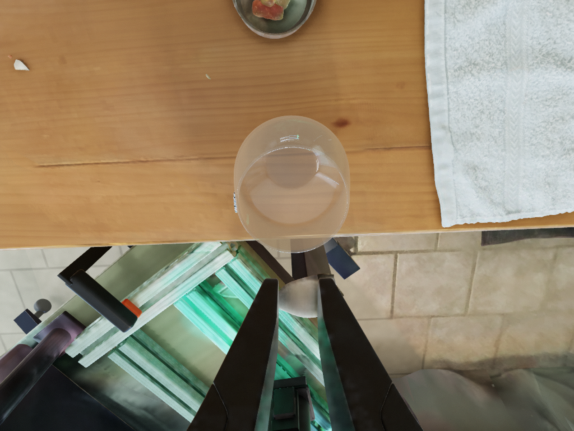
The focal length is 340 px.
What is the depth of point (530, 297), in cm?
139.0
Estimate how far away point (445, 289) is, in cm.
137.8
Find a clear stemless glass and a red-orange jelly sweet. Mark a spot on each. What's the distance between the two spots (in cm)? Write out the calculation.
Clear stemless glass: at (311, 208), depth ≈ 29.6 cm
Red-orange jelly sweet: at (257, 7), depth ≈ 25.4 cm
Difference across the image ≈ 15.6 cm
Depth difference = 29.6 - 25.4 = 4.2 cm
Total distance = √(difference across the image² + depth difference²) = √(15.6² + 4.2²) = 16.2 cm
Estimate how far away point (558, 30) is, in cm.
26.4
